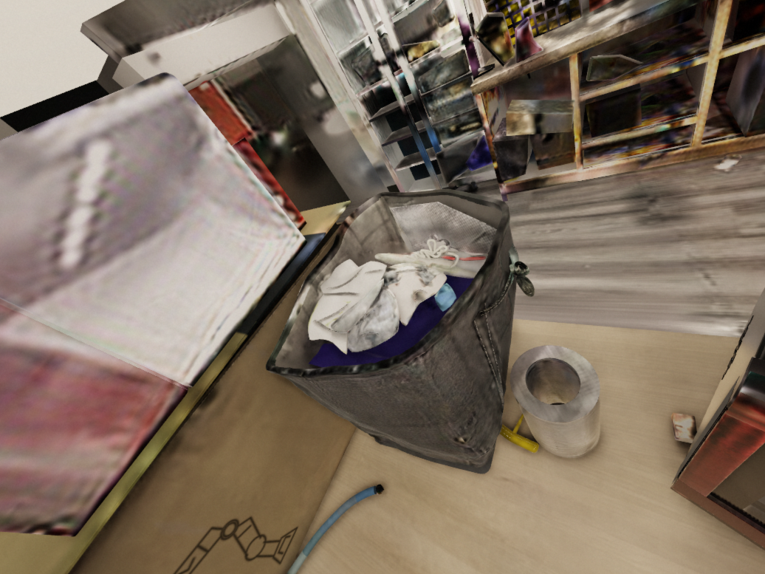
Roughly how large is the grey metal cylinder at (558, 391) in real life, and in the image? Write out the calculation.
Real size ≈ 17.2 cm
Edges: (537, 346), (587, 453)
Size in pixels = √((587 − 537)² + (453 − 346)²) = 118 px
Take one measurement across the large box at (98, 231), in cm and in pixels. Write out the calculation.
Real size ≈ 28.7 cm
Edges: (33, 314), (199, 105)
Size in pixels = √((199 − 33)² + (314 − 105)²) = 267 px
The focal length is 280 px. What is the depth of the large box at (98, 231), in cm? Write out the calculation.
Depth = focal length × real size ÷ size in pixels = 280 × 28.7 ÷ 267 = 30.1 cm
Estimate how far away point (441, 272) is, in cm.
51.1
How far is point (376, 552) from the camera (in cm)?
44.7
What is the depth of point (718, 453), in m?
0.23
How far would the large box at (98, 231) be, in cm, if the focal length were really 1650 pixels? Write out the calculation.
Depth = focal length × real size ÷ size in pixels = 1650 × 28.7 ÷ 267 = 177.4 cm
